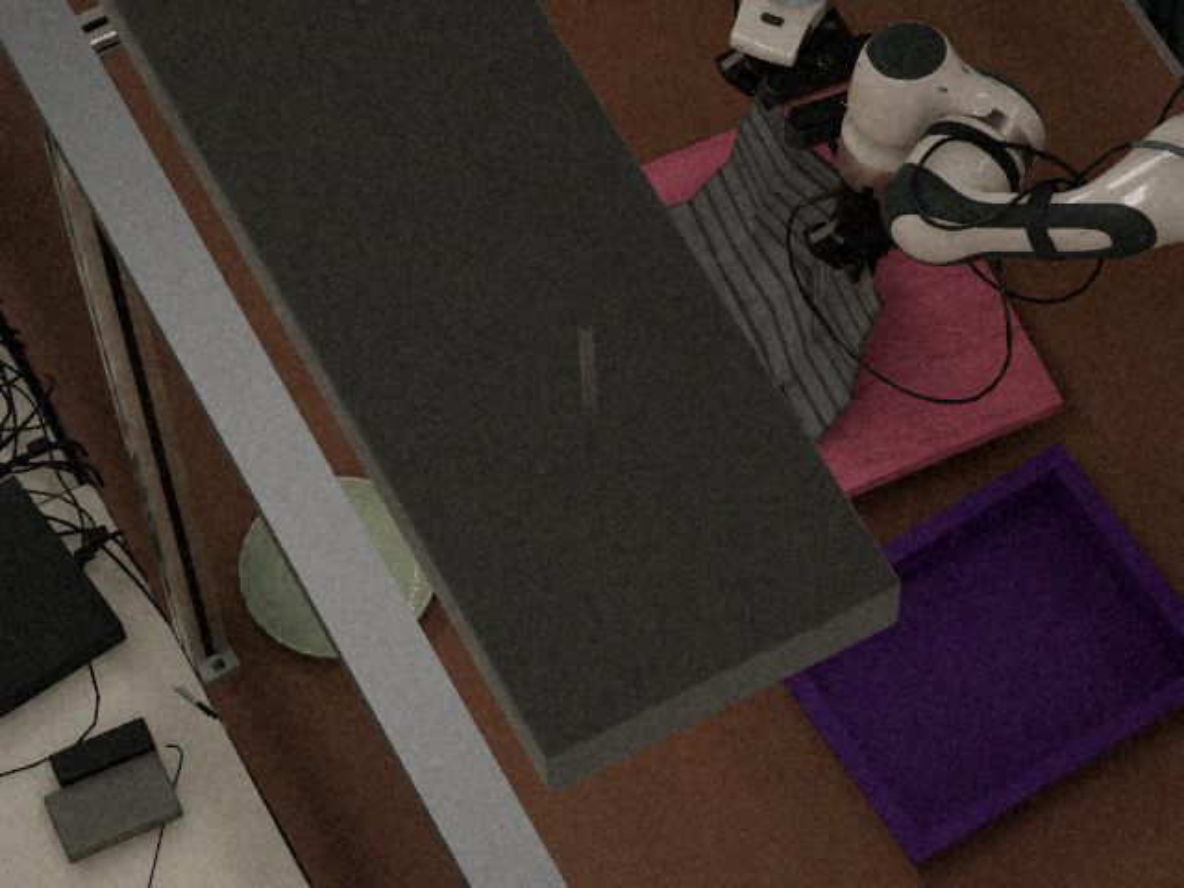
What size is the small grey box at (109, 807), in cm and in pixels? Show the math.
True size ~ 12.1 cm
Edges: (55, 830), (171, 782)
Apparent size = sqrt((171 - 55)**2 + (830 - 782)**2) = 126 px
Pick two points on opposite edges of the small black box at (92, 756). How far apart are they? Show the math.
True size ~ 10.0 cm
Edges: (54, 772), (149, 733)
Apparent size = sqrt((149 - 54)**2 + (772 - 733)**2) = 103 px
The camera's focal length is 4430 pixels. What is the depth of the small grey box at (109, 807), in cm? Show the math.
Depth = focal length * true size / apparent size = 4430 * 12.1 / 126 = 425.4 cm
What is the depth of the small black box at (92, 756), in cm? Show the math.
Depth = focal length * true size / apparent size = 4430 * 10.0 / 103 = 430.1 cm
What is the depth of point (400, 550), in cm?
442.6
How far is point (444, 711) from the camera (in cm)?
303.7
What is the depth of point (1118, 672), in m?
4.340
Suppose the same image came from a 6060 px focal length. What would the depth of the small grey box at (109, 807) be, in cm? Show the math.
Depth = focal length * true size / apparent size = 6060 * 12.1 / 126 = 582.0 cm
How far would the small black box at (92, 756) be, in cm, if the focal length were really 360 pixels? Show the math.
Depth = focal length * true size / apparent size = 360 * 10.0 / 103 = 35.0 cm
